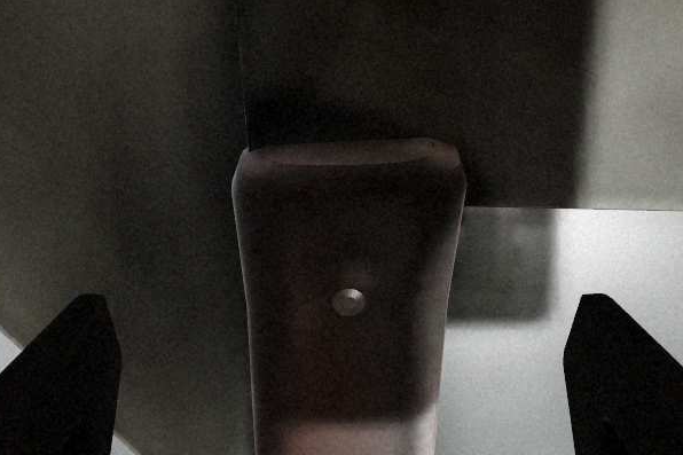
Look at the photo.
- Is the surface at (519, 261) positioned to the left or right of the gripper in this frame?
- right
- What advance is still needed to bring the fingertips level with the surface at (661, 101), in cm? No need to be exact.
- approximately 3 centimetres
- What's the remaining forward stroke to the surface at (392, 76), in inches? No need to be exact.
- approximately 1 inch
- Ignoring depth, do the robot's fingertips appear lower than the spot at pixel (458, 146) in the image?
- yes
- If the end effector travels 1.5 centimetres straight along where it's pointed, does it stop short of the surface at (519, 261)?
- yes
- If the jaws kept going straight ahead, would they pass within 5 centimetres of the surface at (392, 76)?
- yes
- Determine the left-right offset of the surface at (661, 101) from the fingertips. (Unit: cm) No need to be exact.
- 5 centimetres to the right
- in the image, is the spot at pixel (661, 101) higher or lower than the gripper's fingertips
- higher
